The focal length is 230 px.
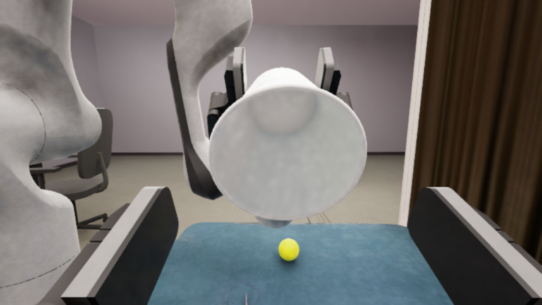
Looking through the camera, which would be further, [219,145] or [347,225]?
[347,225]

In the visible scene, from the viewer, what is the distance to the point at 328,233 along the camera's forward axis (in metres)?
0.697

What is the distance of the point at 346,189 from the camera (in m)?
0.118

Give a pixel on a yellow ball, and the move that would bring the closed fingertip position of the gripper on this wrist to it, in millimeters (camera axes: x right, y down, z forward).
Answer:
(291,248), offset (39, 210, 461)

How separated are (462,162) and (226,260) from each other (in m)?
0.940

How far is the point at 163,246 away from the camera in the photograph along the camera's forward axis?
0.246 ft

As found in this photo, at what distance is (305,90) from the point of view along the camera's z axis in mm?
92

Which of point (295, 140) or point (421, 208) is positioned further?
point (295, 140)

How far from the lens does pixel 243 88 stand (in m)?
0.163

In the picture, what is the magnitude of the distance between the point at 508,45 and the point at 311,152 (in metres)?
1.037

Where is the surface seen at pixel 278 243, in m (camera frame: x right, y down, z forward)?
(0.020, 0.250, 0.645)

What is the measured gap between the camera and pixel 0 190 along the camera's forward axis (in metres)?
0.262

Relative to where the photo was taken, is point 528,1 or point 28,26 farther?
point 528,1

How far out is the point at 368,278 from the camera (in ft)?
1.668

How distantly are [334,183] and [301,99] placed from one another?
79 millimetres

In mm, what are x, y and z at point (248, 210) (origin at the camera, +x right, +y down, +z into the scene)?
(-12, 30, 124)

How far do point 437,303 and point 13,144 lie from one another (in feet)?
2.288

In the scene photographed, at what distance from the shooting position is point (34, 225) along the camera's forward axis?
296 mm
